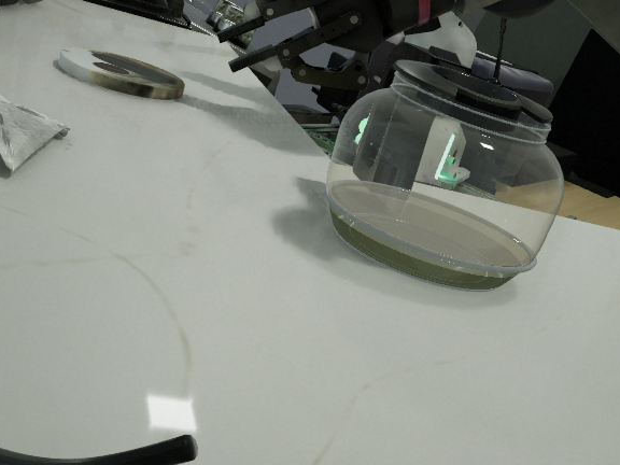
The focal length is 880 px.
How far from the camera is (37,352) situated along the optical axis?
0.283 metres

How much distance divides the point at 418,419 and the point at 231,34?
0.426 metres

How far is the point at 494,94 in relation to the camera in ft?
1.632

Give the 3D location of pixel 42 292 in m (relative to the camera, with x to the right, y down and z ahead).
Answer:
(-0.098, 0.022, 0.323)

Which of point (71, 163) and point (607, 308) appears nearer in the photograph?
point (71, 163)

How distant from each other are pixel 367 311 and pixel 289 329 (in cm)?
5.6

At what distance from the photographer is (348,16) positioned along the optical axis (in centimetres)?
67.2

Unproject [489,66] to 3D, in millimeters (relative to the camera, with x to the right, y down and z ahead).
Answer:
(306, -284, 1502)

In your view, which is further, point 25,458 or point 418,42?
point 418,42

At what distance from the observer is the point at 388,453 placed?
291mm

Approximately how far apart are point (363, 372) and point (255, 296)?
6.4cm

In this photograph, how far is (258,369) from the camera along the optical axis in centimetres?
31.8

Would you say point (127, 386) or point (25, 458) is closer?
point (25, 458)

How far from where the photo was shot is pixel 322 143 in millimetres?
1503

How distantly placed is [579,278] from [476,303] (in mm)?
137

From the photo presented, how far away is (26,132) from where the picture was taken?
0.460 meters

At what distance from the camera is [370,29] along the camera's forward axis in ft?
2.242
